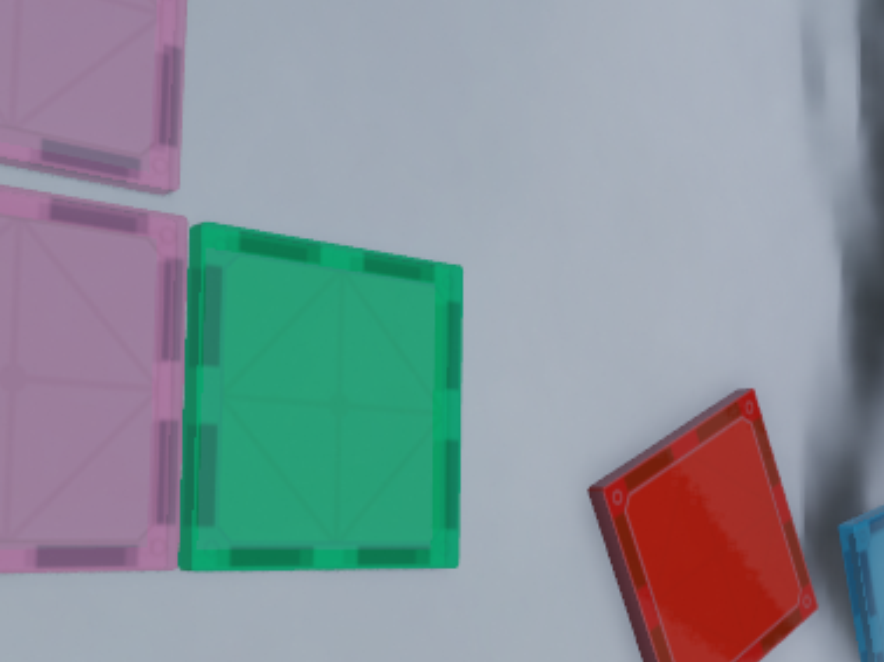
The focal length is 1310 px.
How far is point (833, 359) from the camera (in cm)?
43.5
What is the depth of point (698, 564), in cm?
37.6
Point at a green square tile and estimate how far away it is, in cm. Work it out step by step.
Position in the image: (373, 354)
Opposite edges: (318, 570), (323, 241)
Apparent span = √((323 - 318)² + (570 - 241)²) = 329 px
Physical span ≈ 7.5 cm
Distance = focal length × physical span / apparent span = 1310 × 7.5 / 329 = 29.9 cm
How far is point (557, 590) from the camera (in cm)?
34.9
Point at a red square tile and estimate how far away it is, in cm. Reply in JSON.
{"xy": [716, 621], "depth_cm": 38.0}
